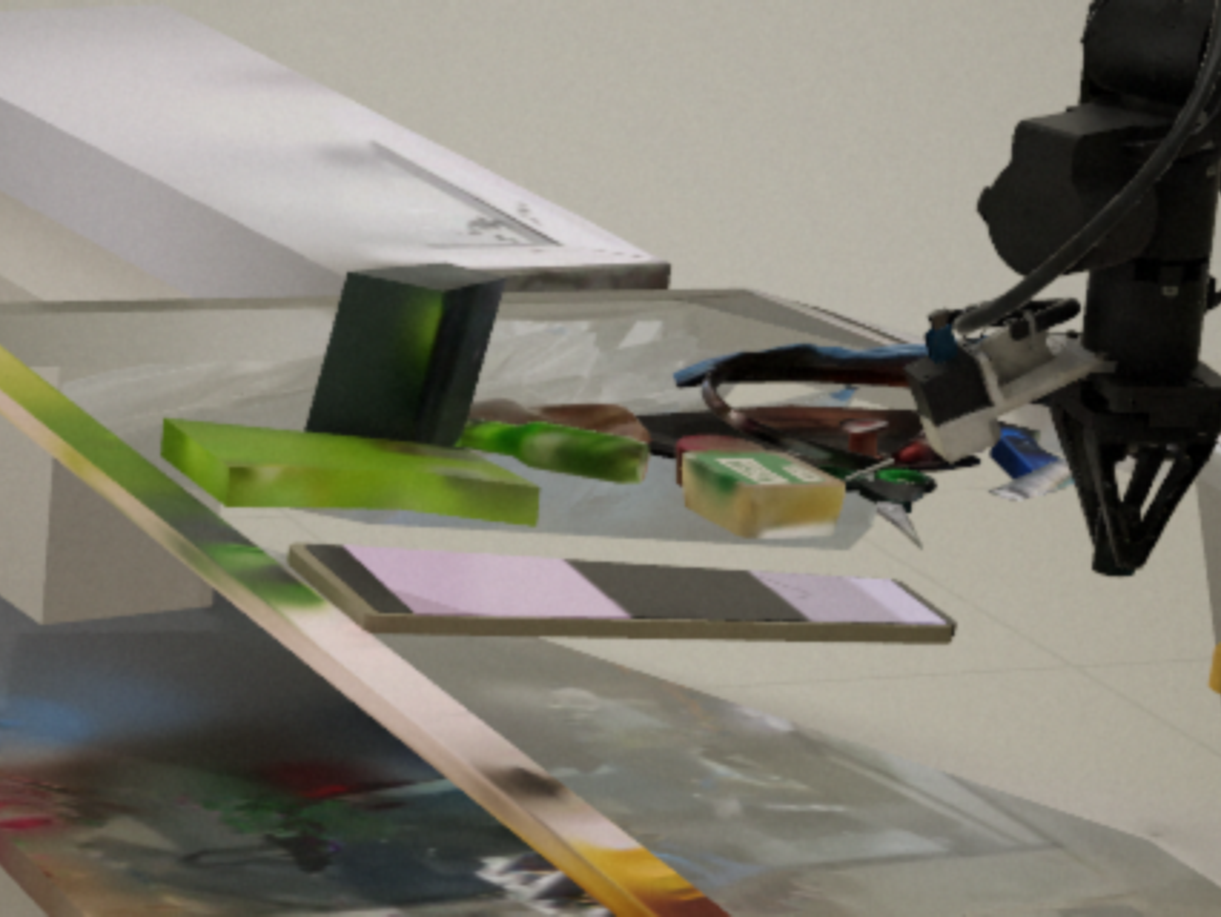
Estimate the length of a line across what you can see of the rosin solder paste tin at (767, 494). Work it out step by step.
Actual size ≈ 8.4 cm
Endpoints: (682, 494), (845, 494)
Apparent size = 845 - 682 = 163 px
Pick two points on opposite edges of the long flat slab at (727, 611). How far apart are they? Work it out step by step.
Actual size ≈ 29.5 cm
Endpoints: (312, 585), (957, 626)
Apparent size = √((957 - 312)² + (626 - 585)²) = 646 px
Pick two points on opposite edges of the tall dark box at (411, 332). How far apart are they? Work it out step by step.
Actual size ≈ 9.0 cm
Endpoints: (382, 438), (430, 264)
Apparent size = √((430 - 382)² + (438 - 264)²) = 180 px
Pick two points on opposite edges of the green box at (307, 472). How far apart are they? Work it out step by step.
Actual size ≈ 19.3 cm
Endpoints: (160, 458), (538, 496)
Apparent size = √((538 - 160)² + (496 - 458)²) = 380 px
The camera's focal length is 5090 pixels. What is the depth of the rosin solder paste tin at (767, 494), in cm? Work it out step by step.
Depth = focal length × actual size / apparent size = 5090 × 8.4 / 163 = 262.3 cm
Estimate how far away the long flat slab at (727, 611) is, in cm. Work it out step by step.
Depth = focal length × actual size / apparent size = 5090 × 29.5 / 646 = 232.4 cm
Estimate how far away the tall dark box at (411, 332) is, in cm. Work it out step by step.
Depth = focal length × actual size / apparent size = 5090 × 9.0 / 180 = 254.5 cm
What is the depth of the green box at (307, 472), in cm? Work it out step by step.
Depth = focal length × actual size / apparent size = 5090 × 19.3 / 380 = 258.5 cm
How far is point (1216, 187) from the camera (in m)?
2.413
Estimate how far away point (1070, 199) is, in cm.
234.0
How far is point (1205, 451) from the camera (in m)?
2.442
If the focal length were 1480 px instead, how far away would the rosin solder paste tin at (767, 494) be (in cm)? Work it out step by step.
Depth = focal length × actual size / apparent size = 1480 × 8.4 / 163 = 76.3 cm
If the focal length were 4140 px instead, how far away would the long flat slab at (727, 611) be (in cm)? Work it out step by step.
Depth = focal length × actual size / apparent size = 4140 × 29.5 / 646 = 189.1 cm
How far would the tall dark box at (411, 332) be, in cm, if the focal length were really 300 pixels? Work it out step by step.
Depth = focal length × actual size / apparent size = 300 × 9.0 / 180 = 15.0 cm
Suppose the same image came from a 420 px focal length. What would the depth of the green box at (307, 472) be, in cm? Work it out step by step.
Depth = focal length × actual size / apparent size = 420 × 19.3 / 380 = 21.3 cm
